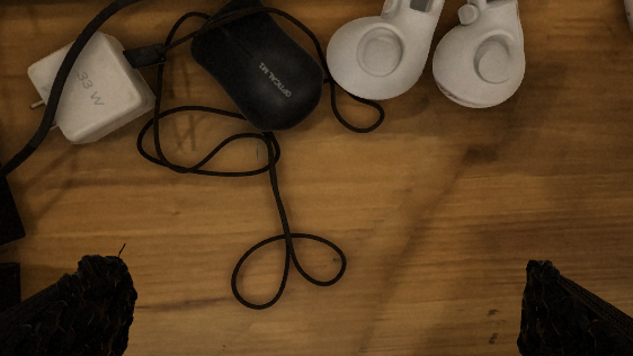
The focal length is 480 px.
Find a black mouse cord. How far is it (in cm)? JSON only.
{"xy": [267, 141], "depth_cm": 35.2}
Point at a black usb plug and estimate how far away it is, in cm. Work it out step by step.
Pixel: (140, 58)
Opposite edges: (127, 60), (163, 52)
Size in the image = sqrt((163 - 127)**2 + (60 - 52)**2) = 37 px
Physical size ~ 2.6 cm
Depth = focal length * physical size / size in the image = 480 * 2.6 / 37 = 33.7 cm
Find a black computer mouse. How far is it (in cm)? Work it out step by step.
Pixel: (230, 54)
Opposite edges: (228, 96), (293, 39)
Size in the image = sqrt((293 - 228)**2 + (96 - 39)**2) = 86 px
Physical size ~ 6.1 cm
Depth = focal length * physical size / size in the image = 480 * 6.1 / 86 = 34.0 cm
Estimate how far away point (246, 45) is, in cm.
32.9
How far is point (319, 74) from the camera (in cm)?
34.2
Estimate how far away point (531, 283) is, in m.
0.093
